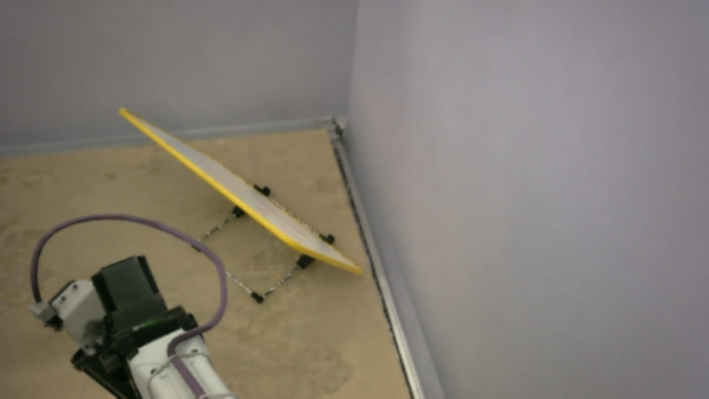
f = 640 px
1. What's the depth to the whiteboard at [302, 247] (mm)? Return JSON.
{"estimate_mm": 761}
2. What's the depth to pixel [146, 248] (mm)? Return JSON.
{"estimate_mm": 1022}
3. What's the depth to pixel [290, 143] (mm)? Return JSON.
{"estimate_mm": 1214}
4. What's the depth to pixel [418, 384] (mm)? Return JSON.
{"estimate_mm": 935}
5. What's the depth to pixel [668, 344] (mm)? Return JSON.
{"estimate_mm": 440}
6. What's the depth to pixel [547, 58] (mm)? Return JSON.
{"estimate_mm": 545}
